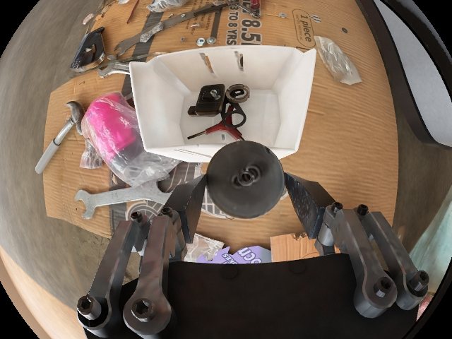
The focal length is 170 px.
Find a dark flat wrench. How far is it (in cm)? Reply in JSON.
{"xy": [169, 23], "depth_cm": 27.9}
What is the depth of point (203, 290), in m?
0.036
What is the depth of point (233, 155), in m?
0.130
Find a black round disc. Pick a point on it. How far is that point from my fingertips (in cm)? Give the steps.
Where the fingertips would meet: at (245, 175), depth ≈ 13.2 cm
Black round disc: at (248, 191), depth ≈ 12.3 cm
Ahead = object depth − fingertip depth = 12.3 − 13.2 = -0.9 cm
Right of the fingertips ≈ 0.2 cm
Down from the fingertips ≈ 1.1 cm
Distance = √(ahead² + right² + down²) = √((-0.9)² + 0.2² + 1.1²) = 1.4 cm
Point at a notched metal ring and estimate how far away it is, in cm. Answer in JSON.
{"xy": [241, 99], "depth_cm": 24.7}
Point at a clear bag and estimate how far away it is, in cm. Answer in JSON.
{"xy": [342, 68], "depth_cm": 26.7}
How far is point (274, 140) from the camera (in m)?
0.256
